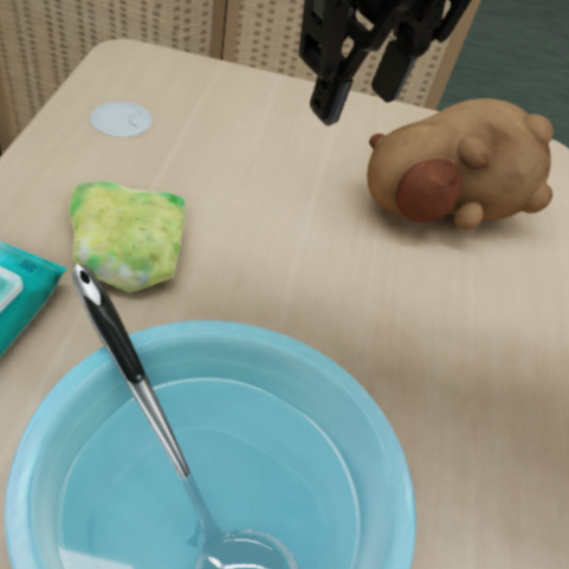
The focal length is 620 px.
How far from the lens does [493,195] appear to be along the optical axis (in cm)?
68.4

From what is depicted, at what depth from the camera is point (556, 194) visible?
32.43 inches

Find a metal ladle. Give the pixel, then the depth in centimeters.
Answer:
(129, 362), 42.5 centimeters

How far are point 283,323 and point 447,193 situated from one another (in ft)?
0.729

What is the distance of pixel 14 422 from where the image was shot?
48.4 centimetres

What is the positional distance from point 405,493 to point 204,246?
0.349 metres

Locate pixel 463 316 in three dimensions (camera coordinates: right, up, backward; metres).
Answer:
(0.181, -0.035, -0.651)

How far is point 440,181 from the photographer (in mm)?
654

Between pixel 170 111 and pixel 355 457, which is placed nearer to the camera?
pixel 355 457

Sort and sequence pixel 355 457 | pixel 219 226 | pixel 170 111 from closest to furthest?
pixel 355 457 → pixel 219 226 → pixel 170 111

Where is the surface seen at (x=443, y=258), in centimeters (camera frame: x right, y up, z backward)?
(17.3, 2.6, -70.6)

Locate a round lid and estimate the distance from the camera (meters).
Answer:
(124, 120), 0.781 meters

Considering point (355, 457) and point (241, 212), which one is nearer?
point (355, 457)

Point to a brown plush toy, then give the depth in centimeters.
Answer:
(506, 157), 66.9 centimeters

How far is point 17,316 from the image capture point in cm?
51.6

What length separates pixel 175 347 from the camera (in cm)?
46.3

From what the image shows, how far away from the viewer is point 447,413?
1.856 ft

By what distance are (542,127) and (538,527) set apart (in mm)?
405

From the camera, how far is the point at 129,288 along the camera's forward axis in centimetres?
58.4

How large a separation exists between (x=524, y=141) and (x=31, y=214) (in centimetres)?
52.3
